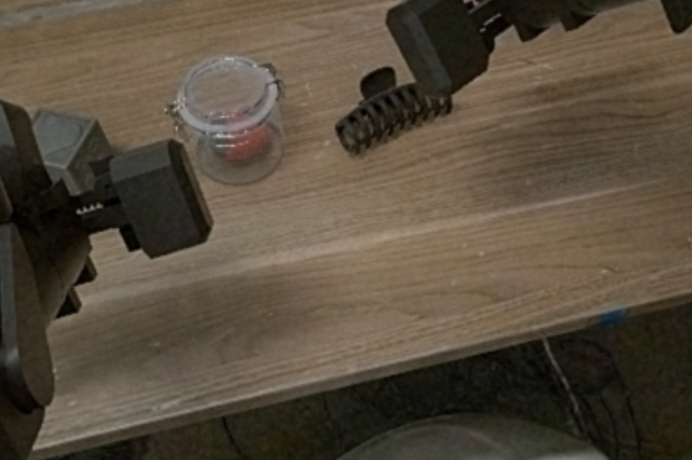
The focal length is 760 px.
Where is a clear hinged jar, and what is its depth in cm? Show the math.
Location: (230, 131)
Edge pixels: (222, 182), (225, 54)
Apparent span = √((225 − 222)² + (182 − 54)²) = 128 px
Actual span ≈ 10.9 cm
Distance from the camera = focal length × actual span / apparent span = 760 × 10.9 / 128 = 64.7 cm
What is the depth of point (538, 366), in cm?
150.0
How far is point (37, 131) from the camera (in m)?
0.635
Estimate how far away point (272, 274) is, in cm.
62.5
